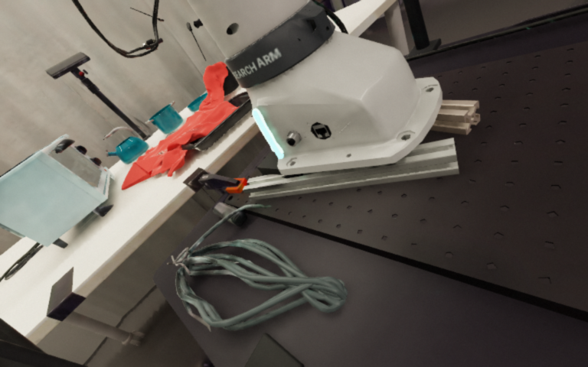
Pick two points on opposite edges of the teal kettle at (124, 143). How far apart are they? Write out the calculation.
Physical size ≈ 13.7 cm
Edge pixels: (112, 156), (136, 132)
Size in the image = √((136 − 112)² + (156 − 132)²) = 34 px
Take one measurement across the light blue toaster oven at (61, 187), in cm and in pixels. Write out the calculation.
Physical size ≈ 33.9 cm
Edge pixels: (9, 231), (98, 158)
Size in the image = √((98 − 9)² + (231 − 158)²) = 115 px
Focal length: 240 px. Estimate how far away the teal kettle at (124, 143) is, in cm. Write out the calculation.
Depth = focal length × physical size / size in the image = 240 × 13.7 / 34 = 96.7 cm
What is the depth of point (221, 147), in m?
0.589
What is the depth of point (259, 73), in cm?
25.0
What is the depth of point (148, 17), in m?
1.231
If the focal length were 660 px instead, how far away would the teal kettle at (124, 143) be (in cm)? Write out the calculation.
Depth = focal length × physical size / size in the image = 660 × 13.7 / 34 = 265.9 cm
